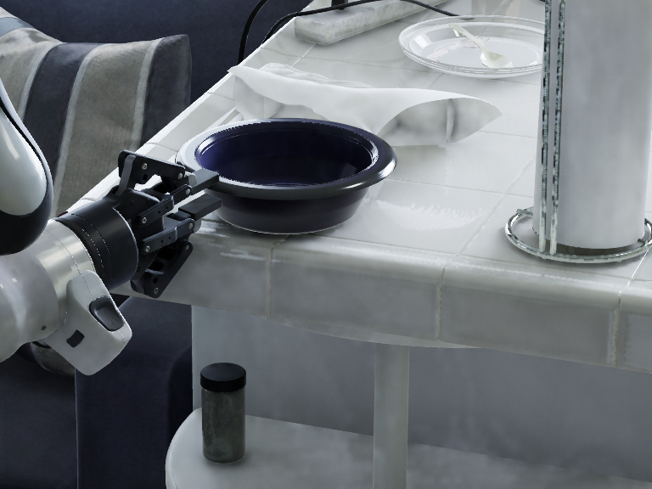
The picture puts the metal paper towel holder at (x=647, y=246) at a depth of 2.3 m.
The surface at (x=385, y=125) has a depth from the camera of 2.5 m.
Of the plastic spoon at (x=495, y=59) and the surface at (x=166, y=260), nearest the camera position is the surface at (x=166, y=260).
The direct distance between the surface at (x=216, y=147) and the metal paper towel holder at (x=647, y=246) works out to 0.4 m.
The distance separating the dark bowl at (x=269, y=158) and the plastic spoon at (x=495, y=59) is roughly 0.4 m.
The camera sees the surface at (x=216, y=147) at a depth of 2.4 m.
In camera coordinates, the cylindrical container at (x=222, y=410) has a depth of 2.6 m.
